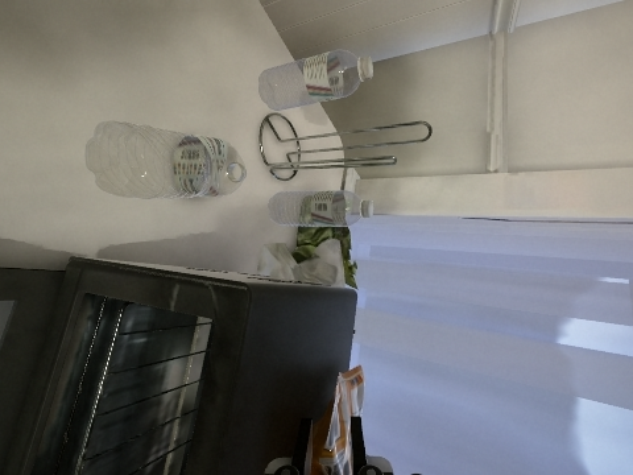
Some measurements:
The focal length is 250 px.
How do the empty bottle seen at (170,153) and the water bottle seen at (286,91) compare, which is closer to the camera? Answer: It looks like the empty bottle is nearer.
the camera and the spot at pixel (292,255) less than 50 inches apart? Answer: yes
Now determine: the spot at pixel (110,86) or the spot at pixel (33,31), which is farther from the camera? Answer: Looks like the spot at pixel (110,86).
